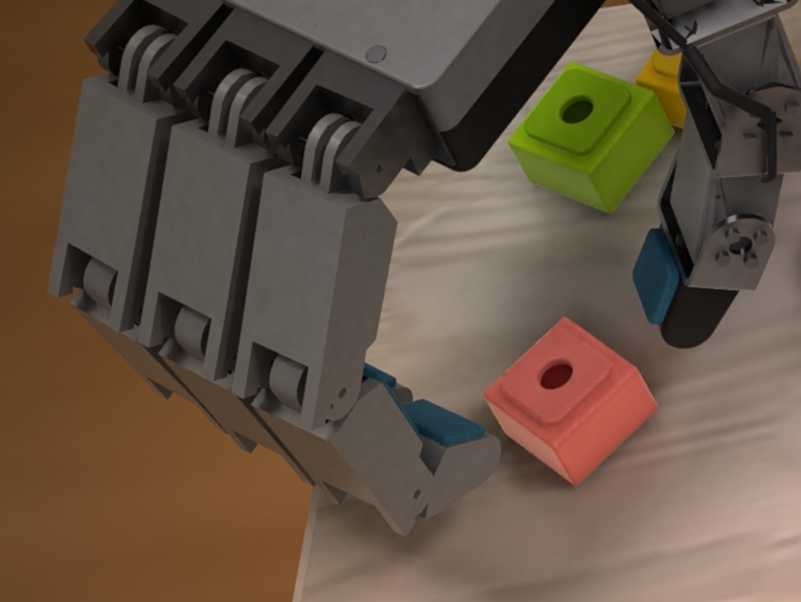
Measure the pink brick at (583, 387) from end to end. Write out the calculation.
True size: about 3.8 cm
Opposite edges: (522, 446), (618, 355)
Size in the image = sqrt((618 - 522)^2 + (446 - 355)^2) = 132 px
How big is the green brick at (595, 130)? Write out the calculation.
True size: about 3.8 cm
Opposite edges: (549, 189), (632, 83)
Size in the image = sqrt((632 - 549)^2 + (189 - 83)^2) = 135 px
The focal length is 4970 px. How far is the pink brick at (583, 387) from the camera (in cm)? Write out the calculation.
Distance from the camera = focal length * true size / size in the image = 4970 * 3.8 / 132 = 143.1 cm
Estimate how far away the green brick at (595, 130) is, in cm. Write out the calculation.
Distance from the camera = focal length * true size / size in the image = 4970 * 3.8 / 135 = 139.9 cm
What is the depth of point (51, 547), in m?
2.419
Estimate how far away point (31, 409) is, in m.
2.479
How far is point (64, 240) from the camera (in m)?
1.280
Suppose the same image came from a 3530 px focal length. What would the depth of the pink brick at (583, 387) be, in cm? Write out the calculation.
Distance from the camera = focal length * true size / size in the image = 3530 * 3.8 / 132 = 101.6 cm
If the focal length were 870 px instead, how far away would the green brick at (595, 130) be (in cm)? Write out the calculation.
Distance from the camera = focal length * true size / size in the image = 870 * 3.8 / 135 = 24.5 cm
